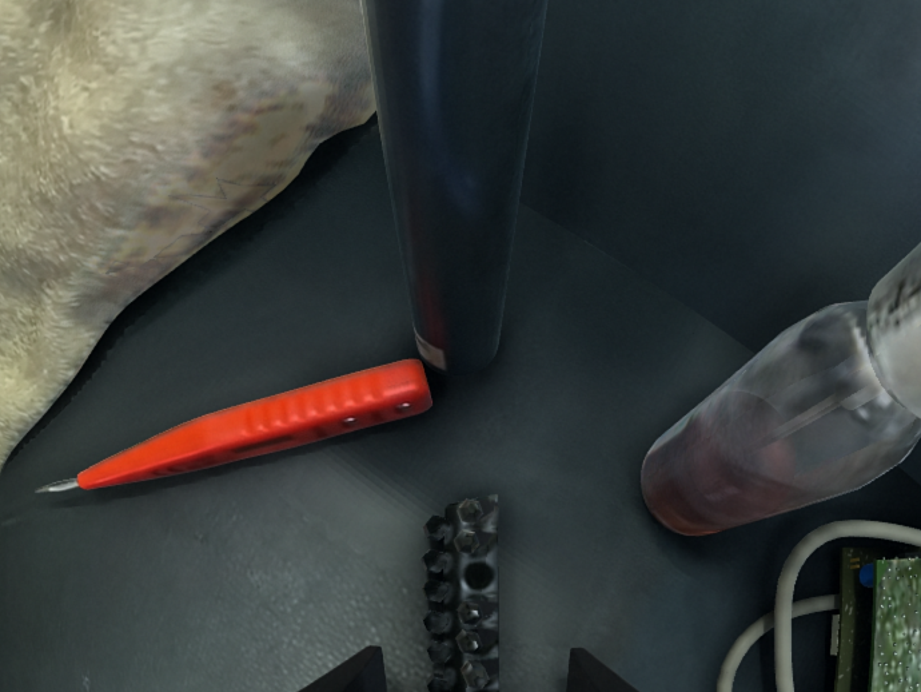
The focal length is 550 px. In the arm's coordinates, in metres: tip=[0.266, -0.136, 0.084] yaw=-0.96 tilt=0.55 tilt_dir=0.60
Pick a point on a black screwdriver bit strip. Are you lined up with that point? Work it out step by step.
Black screwdriver bit strip: pixel (461, 665)
Where the gripper would land: (477, 659)
Gap right in the image ≈ -0.004 m
Gap up in the image ≈ -0.002 m
Image right, in the arm's axes = (cos(yaw), sin(yaw)) = (cos(-0.96), sin(-0.96)) = (0.574, -0.819)
Image up, in the arm's axes = (-sin(yaw), cos(yaw)) = (0.819, 0.574)
Move = gap right · image right + gap up · image up = -0.004 · (0.574, -0.819) + (-0.002) · (0.819, 0.574) = (-0.004, 0.002) m
New position = tip + move = (0.266, -0.136) + (-0.004, 0.002) = (0.262, -0.134) m
Distance to move = √((-0.004)² + 0.002²) = 0.004 m
Lined up (within 0.02 m)? 0.004 < 0.02, so yes
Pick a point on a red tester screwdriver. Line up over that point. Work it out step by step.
Red tester screwdriver: pixel (363, 402)
Where the gripper would land: (477, 659)
Gap right in the image ≈ -0.030 m
Gap up in the image ≈ 0.065 m
Image right, in the arm's axes = (cos(yaw), sin(yaw)) = (cos(-0.96), sin(-0.96)) = (0.574, -0.819)
Image up, in the arm's axes = (-sin(yaw), cos(yaw)) = (0.819, 0.574)
Move = gap right · image right + gap up · image up = -0.030 · (0.574, -0.819) + 0.065 · (0.819, 0.574) = (0.036, 0.062) m
New position = tip + move = (0.266, -0.136) + (0.036, 0.062) = (0.302, -0.074) m
Distance to move = √(0.036² + 0.062²) = 0.072 m
Already lined up (within 0.02 m)? 0.072 ≥ 0.02, so no
